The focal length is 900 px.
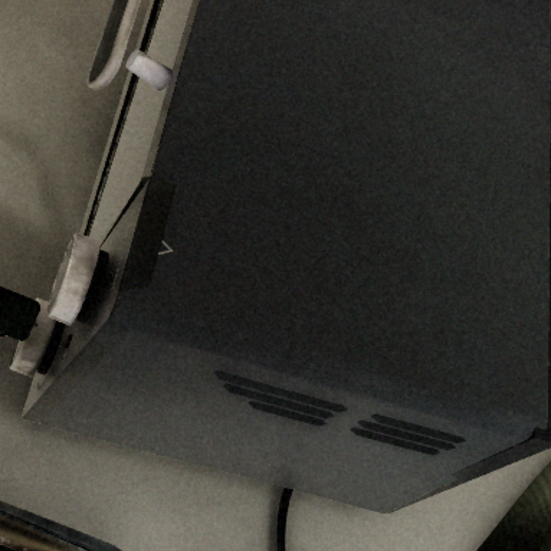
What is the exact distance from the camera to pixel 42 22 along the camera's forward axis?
65.9cm

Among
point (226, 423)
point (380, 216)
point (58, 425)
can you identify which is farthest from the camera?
point (58, 425)

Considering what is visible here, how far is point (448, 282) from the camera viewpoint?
42.3 cm

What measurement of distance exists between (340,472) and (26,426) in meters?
0.19

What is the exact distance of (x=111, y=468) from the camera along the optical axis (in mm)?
541

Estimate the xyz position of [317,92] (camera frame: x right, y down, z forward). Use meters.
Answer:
(0.021, -0.090, 0.445)

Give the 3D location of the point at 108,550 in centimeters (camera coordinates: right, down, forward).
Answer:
(-6.5, 10.7, 35.5)

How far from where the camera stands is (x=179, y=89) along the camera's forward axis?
0.42 meters

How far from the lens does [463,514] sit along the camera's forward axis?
0.60 m

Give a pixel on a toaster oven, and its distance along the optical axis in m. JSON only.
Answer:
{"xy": [376, 291], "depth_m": 0.410}

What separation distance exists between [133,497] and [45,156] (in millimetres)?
239

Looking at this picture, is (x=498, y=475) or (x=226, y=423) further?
(x=498, y=475)

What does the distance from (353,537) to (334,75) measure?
0.29m

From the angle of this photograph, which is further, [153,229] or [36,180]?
[36,180]

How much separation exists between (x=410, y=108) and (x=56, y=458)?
28.6 centimetres

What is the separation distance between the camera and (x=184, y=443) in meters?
0.50

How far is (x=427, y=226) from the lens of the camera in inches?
17.03

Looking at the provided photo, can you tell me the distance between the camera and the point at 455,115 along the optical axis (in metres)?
0.47
